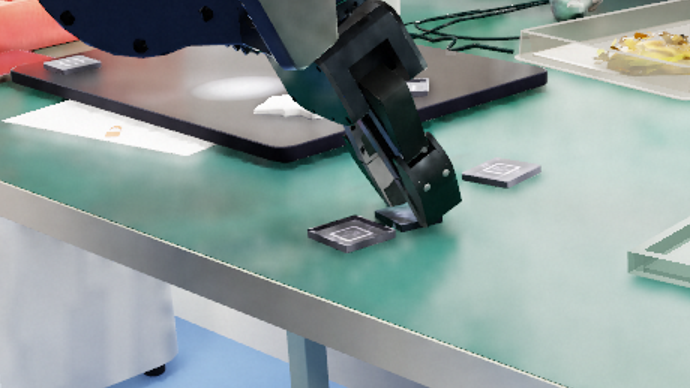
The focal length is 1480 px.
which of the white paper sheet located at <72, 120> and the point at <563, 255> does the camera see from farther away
The white paper sheet located at <72, 120>

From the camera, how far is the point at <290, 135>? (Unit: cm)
101.6cm

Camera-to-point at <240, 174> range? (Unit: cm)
98.7cm

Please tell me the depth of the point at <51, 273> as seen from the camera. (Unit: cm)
234.8cm

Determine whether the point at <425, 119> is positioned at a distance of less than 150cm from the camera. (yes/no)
Yes

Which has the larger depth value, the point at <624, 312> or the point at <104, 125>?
The point at <104, 125>

